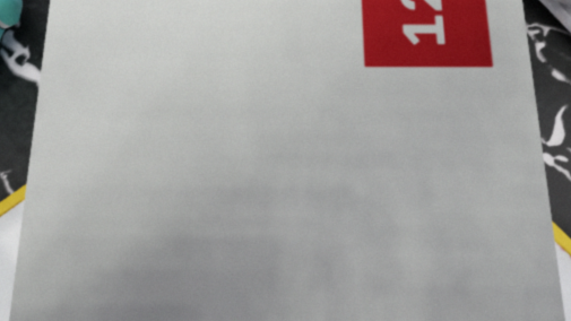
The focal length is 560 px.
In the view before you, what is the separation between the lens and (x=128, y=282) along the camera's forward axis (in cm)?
5.8

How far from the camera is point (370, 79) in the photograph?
0.062m

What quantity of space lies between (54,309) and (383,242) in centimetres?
3.4

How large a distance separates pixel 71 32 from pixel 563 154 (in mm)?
275

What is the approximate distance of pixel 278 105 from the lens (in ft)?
0.203

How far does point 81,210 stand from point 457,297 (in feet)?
0.130

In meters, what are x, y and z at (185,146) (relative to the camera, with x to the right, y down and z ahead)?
(-0.011, -0.002, 0.061)

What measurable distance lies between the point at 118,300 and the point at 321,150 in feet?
0.085

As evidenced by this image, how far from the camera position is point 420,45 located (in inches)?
2.49

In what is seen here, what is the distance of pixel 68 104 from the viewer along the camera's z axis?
6.1cm

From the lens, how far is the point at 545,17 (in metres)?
0.309

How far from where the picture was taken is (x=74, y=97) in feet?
0.202

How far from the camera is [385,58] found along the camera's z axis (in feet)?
0.206

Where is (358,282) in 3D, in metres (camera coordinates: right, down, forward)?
(0.007, 0.012, 0.059)

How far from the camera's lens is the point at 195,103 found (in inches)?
2.43

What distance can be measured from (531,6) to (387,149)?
295mm

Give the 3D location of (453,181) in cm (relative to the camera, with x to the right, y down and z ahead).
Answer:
(1.8, 0.2, 6.1)

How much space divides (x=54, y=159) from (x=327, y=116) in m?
0.030
